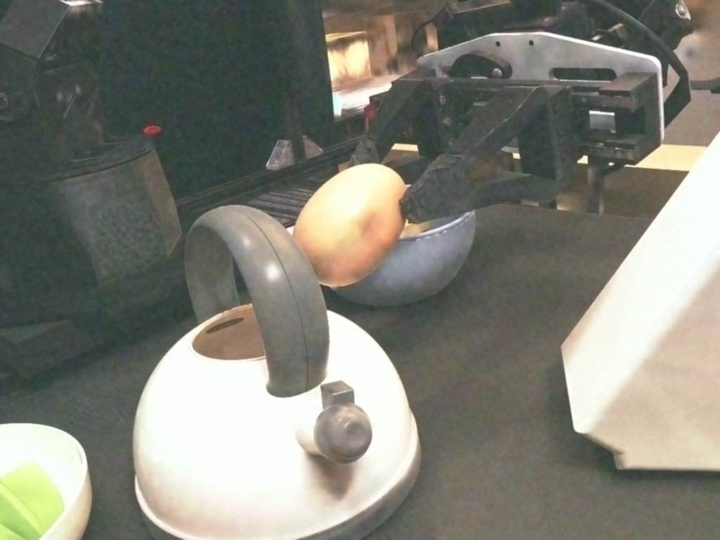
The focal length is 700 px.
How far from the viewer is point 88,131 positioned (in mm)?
481

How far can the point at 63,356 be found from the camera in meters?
0.411

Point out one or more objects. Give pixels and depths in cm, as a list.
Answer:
- white toy kettle [306, 432]: 24.7 cm
- smooth ovoid [339, 256]: 28.9 cm

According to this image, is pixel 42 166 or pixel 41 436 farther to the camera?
pixel 42 166

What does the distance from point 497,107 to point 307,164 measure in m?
0.519

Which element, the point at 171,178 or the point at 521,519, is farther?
the point at 171,178

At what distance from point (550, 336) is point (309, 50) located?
61.5 centimetres

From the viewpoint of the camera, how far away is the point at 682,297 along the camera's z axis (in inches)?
9.83

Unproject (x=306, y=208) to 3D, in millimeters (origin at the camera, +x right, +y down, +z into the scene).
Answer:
(-23, -26, 299)

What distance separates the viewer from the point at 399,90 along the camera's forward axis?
357 millimetres

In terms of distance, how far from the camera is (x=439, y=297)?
465 mm

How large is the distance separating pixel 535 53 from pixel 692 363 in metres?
0.172

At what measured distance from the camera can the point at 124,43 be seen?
66.8 cm

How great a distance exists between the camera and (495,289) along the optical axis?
18.33 inches

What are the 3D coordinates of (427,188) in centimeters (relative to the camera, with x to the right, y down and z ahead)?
(2.9, -3.5, 29.8)

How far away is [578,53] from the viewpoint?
0.329 m

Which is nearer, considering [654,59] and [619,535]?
[619,535]

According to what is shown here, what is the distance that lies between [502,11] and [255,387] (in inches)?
26.25
